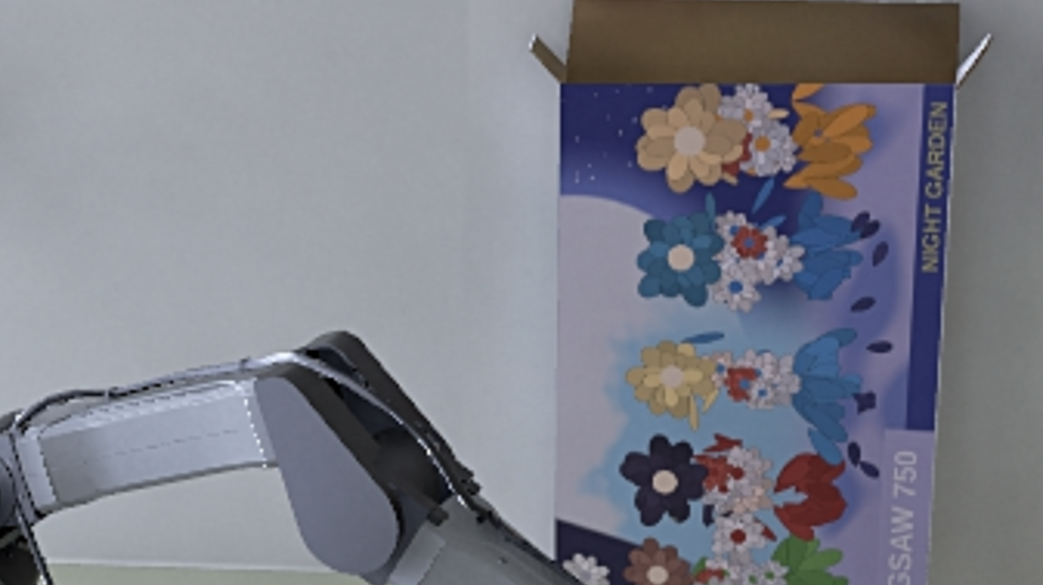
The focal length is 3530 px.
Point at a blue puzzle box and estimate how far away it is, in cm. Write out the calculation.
Position in the image: (688, 478)
Edges: (557, 296), (943, 319)
Span in the image = sqrt((943 - 557)^2 + (319 - 296)^2) = 387 px
True span ≈ 25.7 cm
Distance from the camera = focal length * true span / span in the image = 3530 * 25.7 / 387 = 234.4 cm
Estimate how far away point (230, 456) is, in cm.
204.5
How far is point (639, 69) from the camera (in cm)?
239.0
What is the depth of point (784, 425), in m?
2.406
